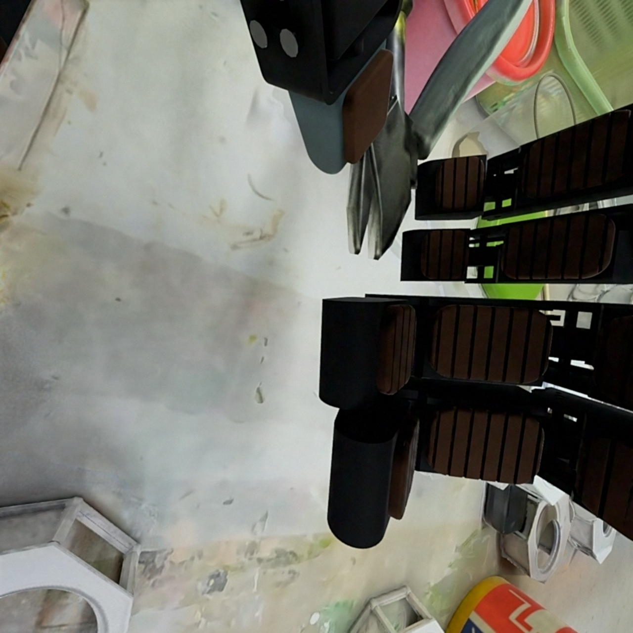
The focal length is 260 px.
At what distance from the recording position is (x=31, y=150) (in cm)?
13.2

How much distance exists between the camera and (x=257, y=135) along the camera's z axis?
0.608 ft

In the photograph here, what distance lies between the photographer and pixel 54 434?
0.454 feet

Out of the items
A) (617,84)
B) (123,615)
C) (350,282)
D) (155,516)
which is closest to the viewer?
(123,615)

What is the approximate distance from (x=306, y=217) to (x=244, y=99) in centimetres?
8.9

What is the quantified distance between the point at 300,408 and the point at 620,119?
8.19 inches

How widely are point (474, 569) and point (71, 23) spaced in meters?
0.609

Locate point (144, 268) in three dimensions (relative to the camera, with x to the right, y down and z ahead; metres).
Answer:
(-0.104, -0.029, 0.156)

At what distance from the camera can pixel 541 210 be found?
9.3 centimetres

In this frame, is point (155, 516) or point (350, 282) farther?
point (350, 282)

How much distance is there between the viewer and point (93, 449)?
0.146m

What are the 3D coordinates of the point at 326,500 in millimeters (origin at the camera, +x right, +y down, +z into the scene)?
(8, 156, 219)

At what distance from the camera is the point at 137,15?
0.151 meters

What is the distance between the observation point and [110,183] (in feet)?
0.482

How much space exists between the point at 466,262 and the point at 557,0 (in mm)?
304

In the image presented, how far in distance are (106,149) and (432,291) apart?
11.18 inches

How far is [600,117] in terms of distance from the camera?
6.9cm

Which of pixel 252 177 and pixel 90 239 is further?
pixel 252 177

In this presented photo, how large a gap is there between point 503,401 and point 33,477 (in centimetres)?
21.7

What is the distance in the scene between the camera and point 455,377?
6.2 cm

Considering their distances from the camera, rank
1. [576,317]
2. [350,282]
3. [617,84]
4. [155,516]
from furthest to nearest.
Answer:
[617,84] → [350,282] → [155,516] → [576,317]

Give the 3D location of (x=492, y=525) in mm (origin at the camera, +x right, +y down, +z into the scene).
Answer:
(217, 258, 317)

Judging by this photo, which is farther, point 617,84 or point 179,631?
point 617,84
